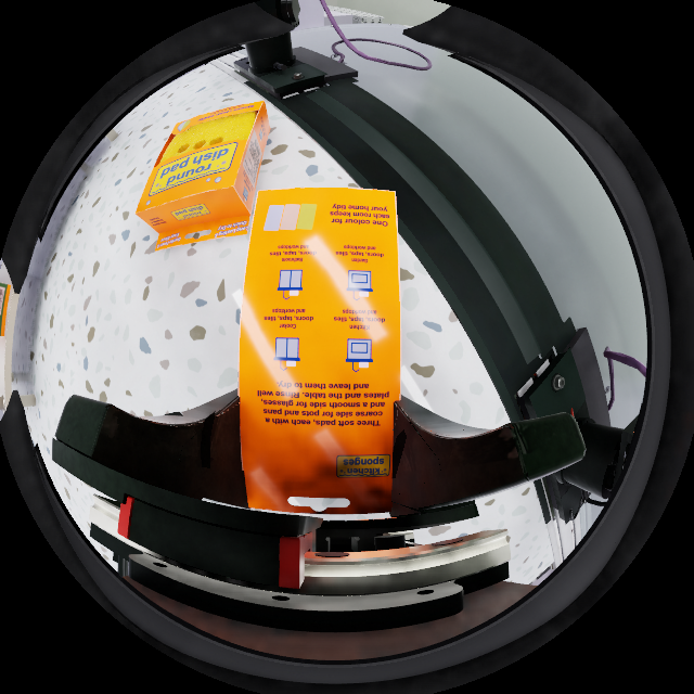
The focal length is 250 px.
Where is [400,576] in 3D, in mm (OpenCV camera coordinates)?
(8, 34, 24)

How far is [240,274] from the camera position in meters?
0.173

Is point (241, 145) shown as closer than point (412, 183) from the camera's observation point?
Yes

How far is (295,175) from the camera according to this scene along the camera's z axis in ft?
0.595

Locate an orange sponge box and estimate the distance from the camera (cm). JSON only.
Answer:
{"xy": [321, 265], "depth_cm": 10.4}

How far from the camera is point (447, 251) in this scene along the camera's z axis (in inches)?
7.11

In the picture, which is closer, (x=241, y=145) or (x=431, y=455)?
(x=431, y=455)

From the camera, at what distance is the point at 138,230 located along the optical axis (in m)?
0.171

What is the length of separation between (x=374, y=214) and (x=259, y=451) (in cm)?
12.2

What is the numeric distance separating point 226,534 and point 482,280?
0.720ft

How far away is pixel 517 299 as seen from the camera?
0.178 meters

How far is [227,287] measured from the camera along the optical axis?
17.2 centimetres

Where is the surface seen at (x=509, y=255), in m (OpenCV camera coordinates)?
(0.148, -0.084, 0.181)

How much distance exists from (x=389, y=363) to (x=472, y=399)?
116 millimetres

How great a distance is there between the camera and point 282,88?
0.168 metres

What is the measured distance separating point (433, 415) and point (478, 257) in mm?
161

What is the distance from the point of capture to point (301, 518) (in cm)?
2.7

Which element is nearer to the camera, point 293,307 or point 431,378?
point 293,307
